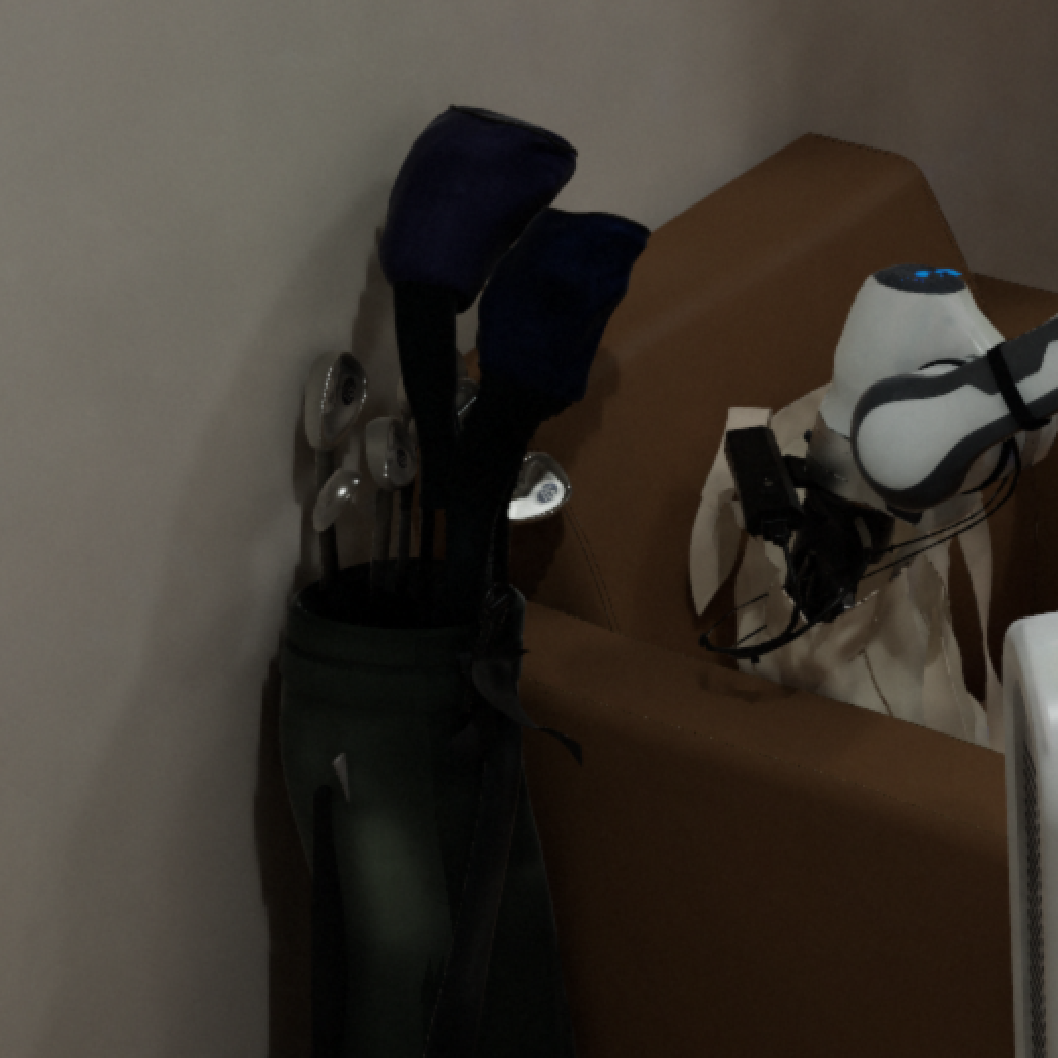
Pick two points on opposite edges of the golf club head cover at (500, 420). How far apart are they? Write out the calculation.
Actual size ≈ 28.6 cm
Edge pixels: (441, 564), (588, 211)
Size in the image = √((588 - 441)² + (564 - 211)²) = 382 px
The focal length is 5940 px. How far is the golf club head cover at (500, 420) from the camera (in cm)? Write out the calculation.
Depth = focal length · actual size / size in the image = 5940 · 28.6 / 382 = 444.7 cm
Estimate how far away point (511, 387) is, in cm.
441.7
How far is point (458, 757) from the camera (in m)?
4.455
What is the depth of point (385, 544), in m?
4.466
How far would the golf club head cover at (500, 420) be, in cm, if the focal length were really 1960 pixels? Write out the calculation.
Depth = focal length · actual size / size in the image = 1960 · 28.6 / 382 = 146.7 cm
